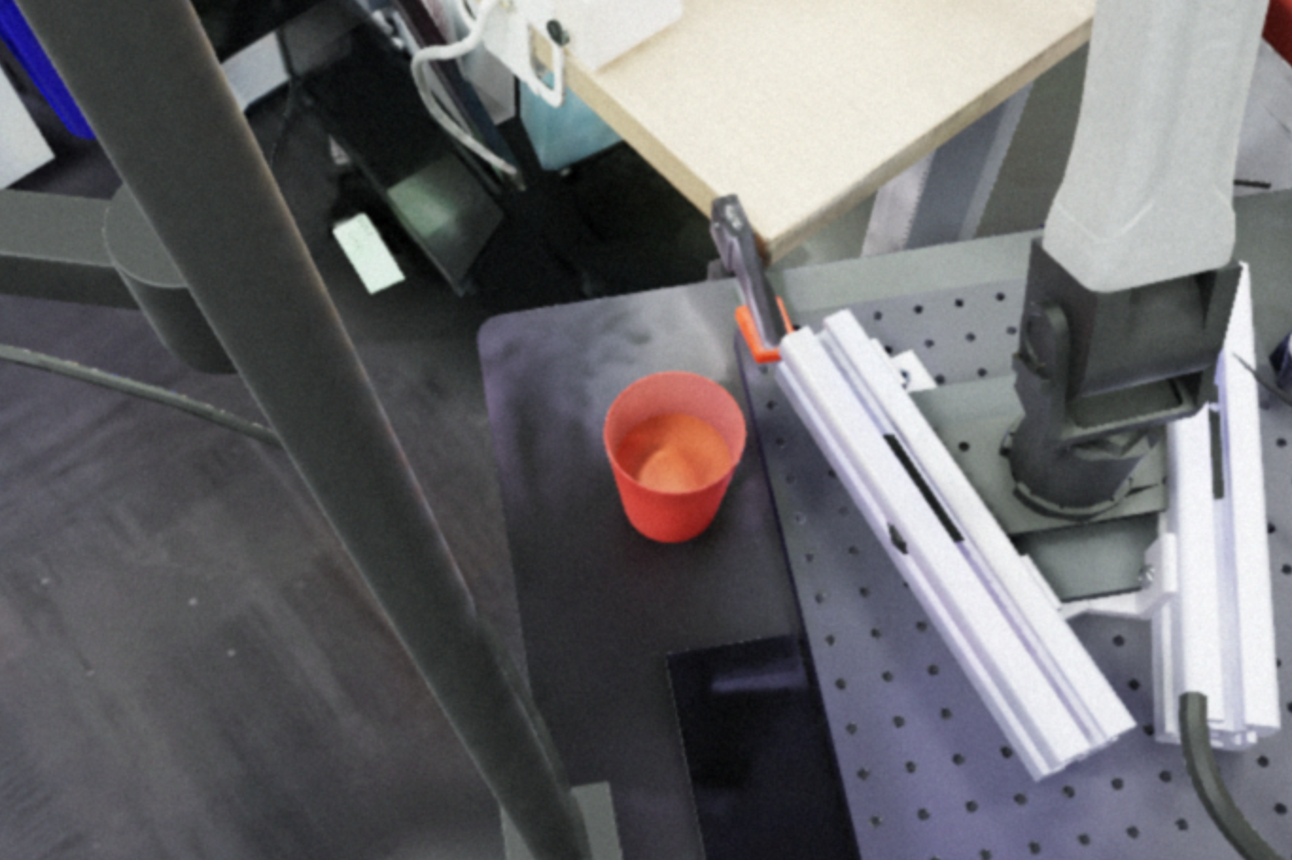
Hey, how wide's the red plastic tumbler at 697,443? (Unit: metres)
about 0.074 m

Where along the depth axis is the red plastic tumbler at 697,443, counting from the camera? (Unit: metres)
about 0.678 m

